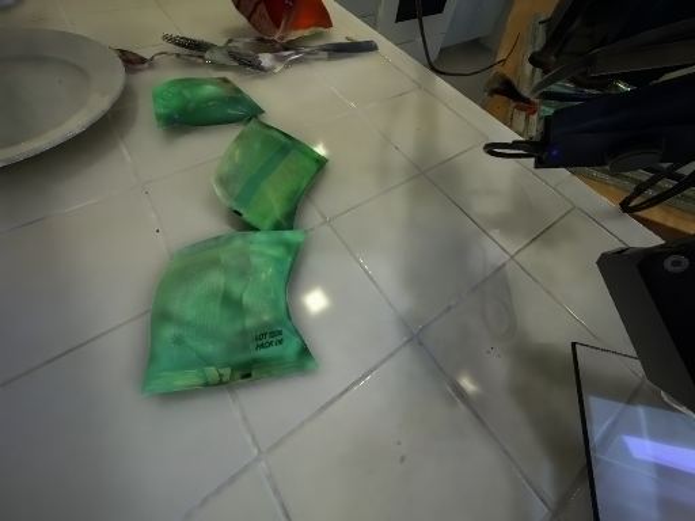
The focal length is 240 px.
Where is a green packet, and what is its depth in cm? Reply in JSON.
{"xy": [200, 292], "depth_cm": 14.1}
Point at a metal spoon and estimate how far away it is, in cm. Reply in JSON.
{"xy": [136, 59], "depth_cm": 27.6}
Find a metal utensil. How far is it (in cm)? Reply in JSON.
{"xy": [265, 64], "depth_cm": 29.3}
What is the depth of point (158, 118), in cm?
21.5
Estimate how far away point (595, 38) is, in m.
0.518
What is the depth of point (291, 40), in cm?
33.4
